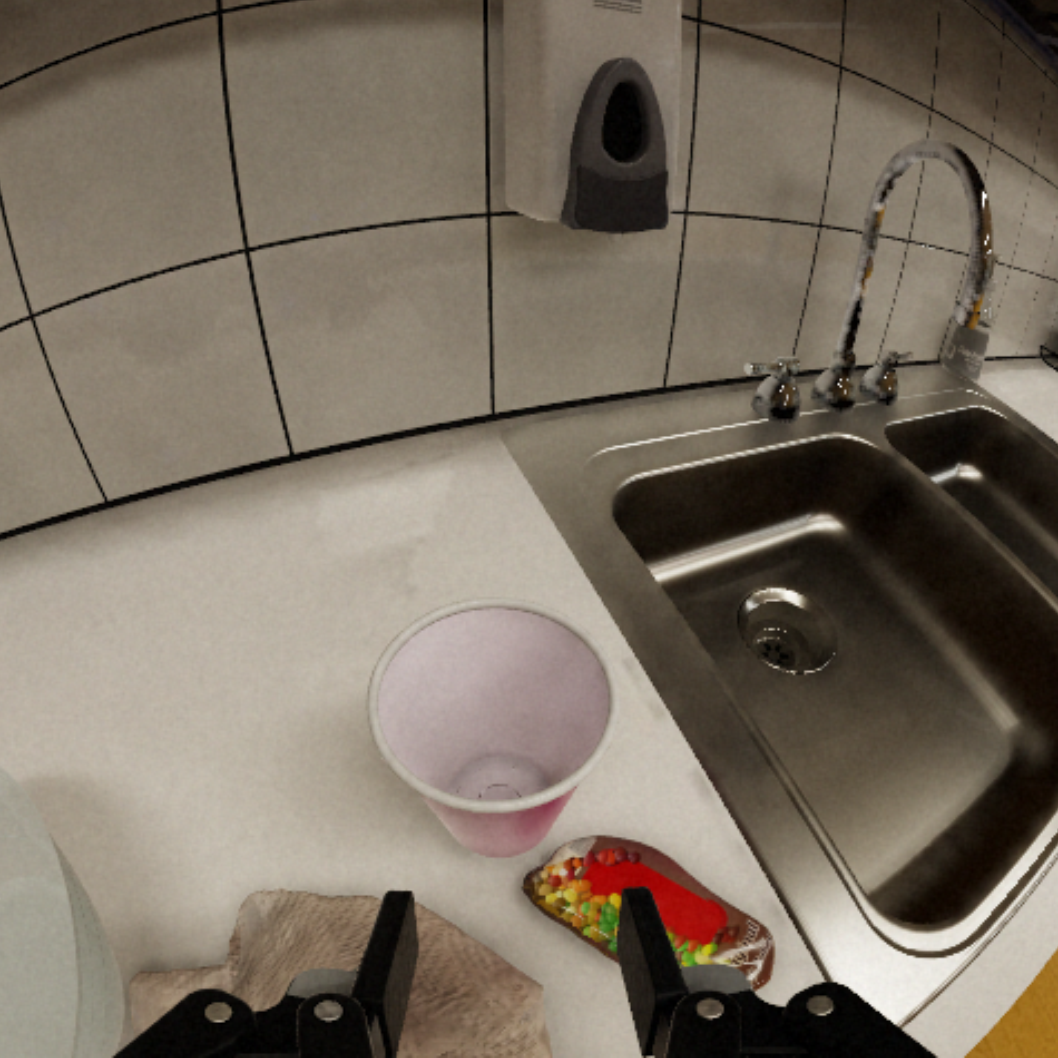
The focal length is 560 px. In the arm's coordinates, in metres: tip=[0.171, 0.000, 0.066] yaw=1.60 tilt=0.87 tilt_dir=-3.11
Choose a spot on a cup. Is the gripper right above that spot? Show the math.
Cup: at (493, 667)
Where the gripper would land: (516, 960)
Offset right in the image ≈ -0.010 m
Offset up in the image ≈ 0.117 m
Image right, in the arm's axes = (cos(yaw), sin(yaw)) = (cos(1.60), sin(1.60)) = (-0.029, 1.000)
Image up, in the arm's axes = (-sin(yaw), cos(yaw)) = (-1.000, -0.029)
Move = offset right × image right + offset up × image up = -0.010 × (-0.029, 1.000) + 0.117 × (-1.000, -0.029) = (-0.117, -0.013) m
Target = tip + move = (0.171, 0.000) + (-0.117, -0.013) = (0.054, -0.013) m
Distance to move = √((-0.117)² + (-0.013)²) = 0.118 m
Lined up (within 0.02 m)? 0.118 ≥ 0.02, so no
